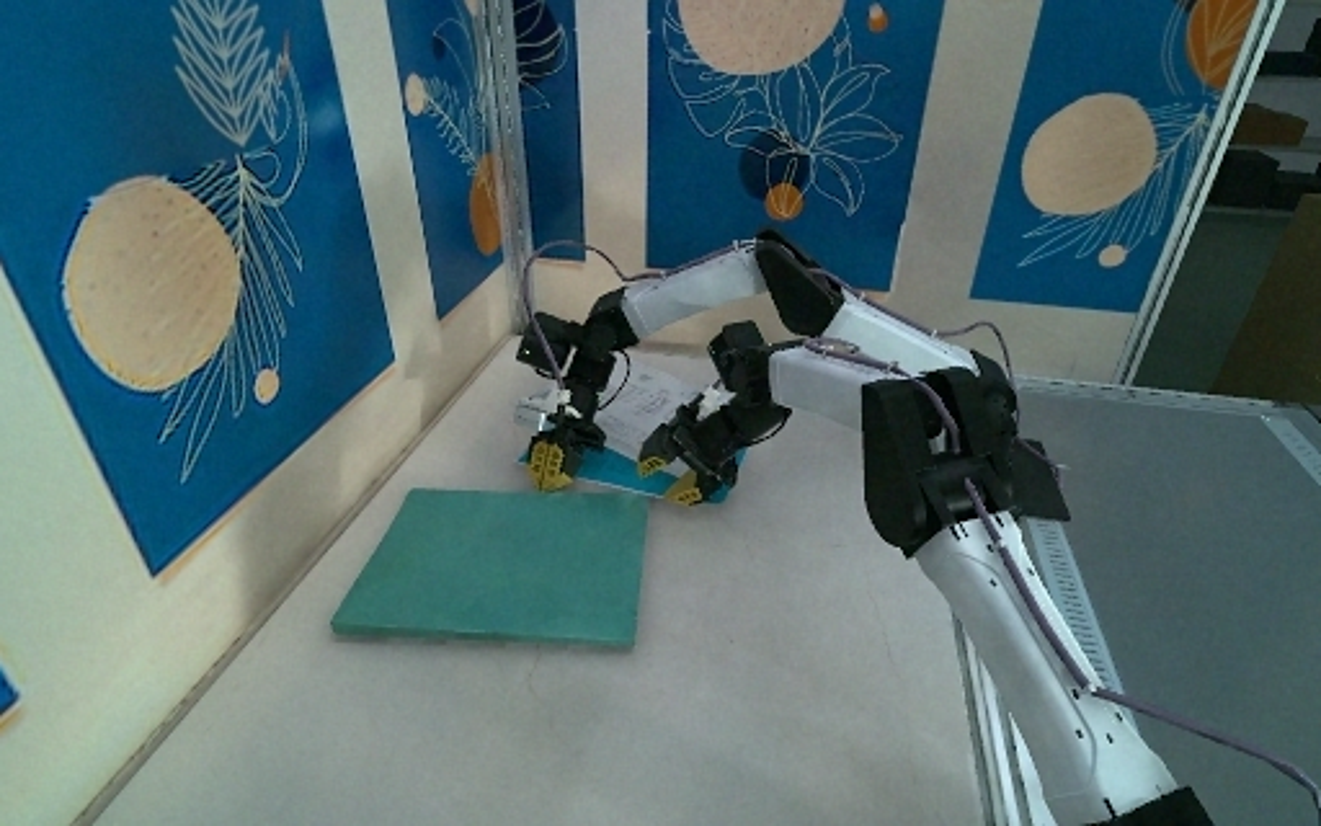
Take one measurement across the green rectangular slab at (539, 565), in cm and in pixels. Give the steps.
Real size ~ 30.9 cm
Edges: (369, 559), (642, 570)
Size in the image = sqrt((642 - 369)**2 + (570 - 559)**2) = 273 px
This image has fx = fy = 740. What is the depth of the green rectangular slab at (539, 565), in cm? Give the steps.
Distance = focal length * real size / size in the image = 740 * 30.9 / 273 = 83.8 cm
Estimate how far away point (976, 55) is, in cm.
102.9
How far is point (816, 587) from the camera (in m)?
0.826
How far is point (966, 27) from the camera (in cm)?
101.5
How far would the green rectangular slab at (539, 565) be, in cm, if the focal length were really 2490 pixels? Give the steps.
Distance = focal length * real size / size in the image = 2490 * 30.9 / 273 = 281.8 cm
